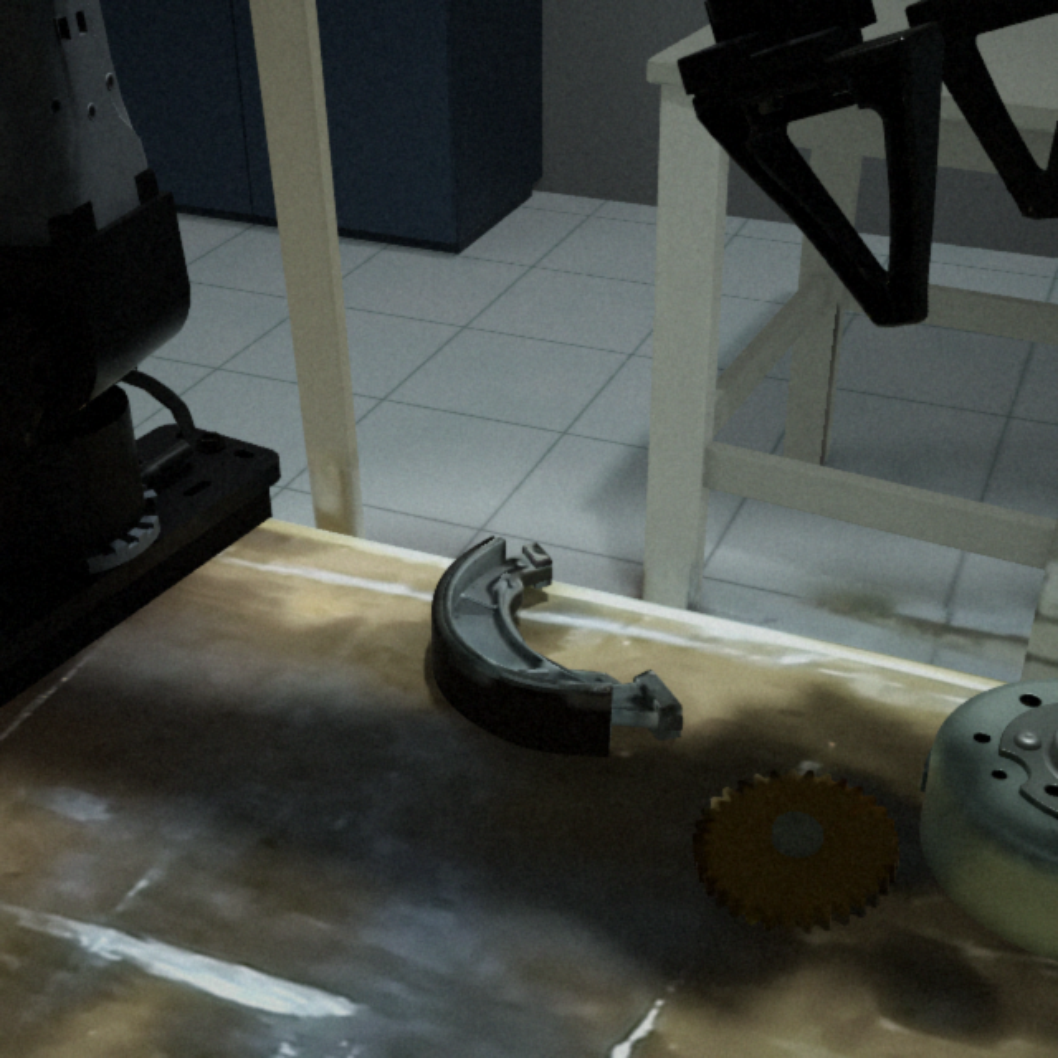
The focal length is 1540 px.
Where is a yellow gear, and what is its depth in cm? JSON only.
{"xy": [825, 848], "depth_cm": 48.2}
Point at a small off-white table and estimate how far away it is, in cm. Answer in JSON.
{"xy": [681, 460], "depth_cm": 170.6}
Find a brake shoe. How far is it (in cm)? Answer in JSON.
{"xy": [498, 690], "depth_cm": 55.1}
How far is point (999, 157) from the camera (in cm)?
46.7
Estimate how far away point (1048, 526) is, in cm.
154.7
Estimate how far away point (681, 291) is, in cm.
161.1
